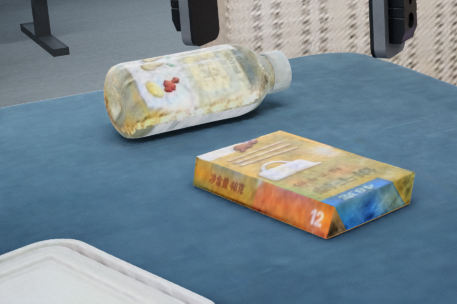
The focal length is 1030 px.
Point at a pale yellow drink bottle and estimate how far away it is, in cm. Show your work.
Pixel: (132, 95)
Opposite edges: (182, 52), (196, 125)
Span in pixels = √((196 - 182)² + (125 - 52)²) = 74 px
Actual span ≈ 6.8 cm
Depth = focal length × actual span / span in pixels = 1030 × 6.8 / 74 = 94.6 cm
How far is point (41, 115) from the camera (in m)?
1.019
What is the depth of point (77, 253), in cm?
67.8
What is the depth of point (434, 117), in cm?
94.2
